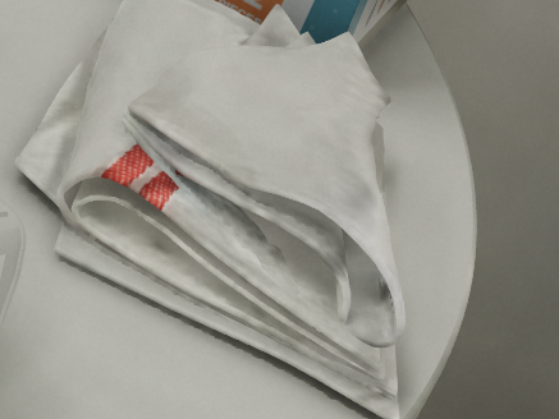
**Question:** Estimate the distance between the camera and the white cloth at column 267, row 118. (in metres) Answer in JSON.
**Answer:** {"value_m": 0.792}

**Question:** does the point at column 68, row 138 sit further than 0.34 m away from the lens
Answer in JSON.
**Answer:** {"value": true}

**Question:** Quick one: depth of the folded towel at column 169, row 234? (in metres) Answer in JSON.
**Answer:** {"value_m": 0.765}

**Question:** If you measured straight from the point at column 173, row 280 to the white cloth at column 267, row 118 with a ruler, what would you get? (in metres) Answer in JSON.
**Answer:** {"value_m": 0.070}

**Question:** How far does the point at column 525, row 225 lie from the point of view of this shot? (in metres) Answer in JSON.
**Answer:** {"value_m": 1.469}

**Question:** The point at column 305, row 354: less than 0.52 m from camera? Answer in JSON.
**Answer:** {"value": false}

